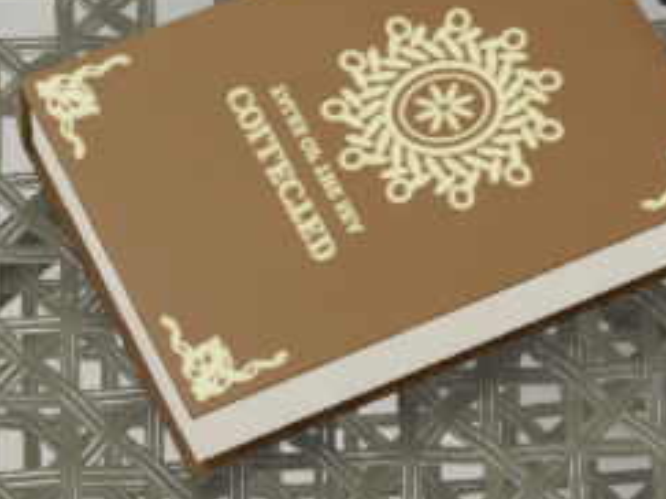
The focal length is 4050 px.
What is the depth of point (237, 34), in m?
1.45
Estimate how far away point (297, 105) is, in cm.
143.7
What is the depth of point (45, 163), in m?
1.47
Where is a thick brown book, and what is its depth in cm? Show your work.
Position in the image: (349, 259)
Opposite edges: (93, 284), (663, 44)
Apparent span = sqrt((663 - 93)^2 + (284 - 44)^2) = 618 px
Actual span: about 22.1 cm
Distance from the camera = focal length * actual span / apparent span = 4050 * 22.1 / 618 = 144.8 cm
